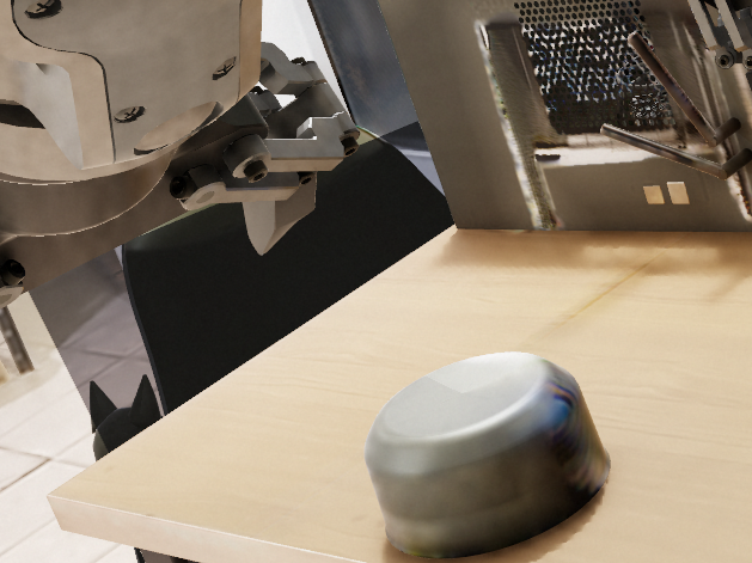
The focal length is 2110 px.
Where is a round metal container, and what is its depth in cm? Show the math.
Location: (452, 430)
Edge pixels: (374, 490), (591, 418)
Span in the image = sqrt((591 - 374)**2 + (490 - 418)**2) = 229 px
Physical span ~ 11.5 cm
Distance from the camera = focal length * physical span / span in the image = 2110 * 11.5 / 229 = 106.0 cm
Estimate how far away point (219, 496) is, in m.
1.203
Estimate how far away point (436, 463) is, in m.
1.028
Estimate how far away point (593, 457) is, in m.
1.063
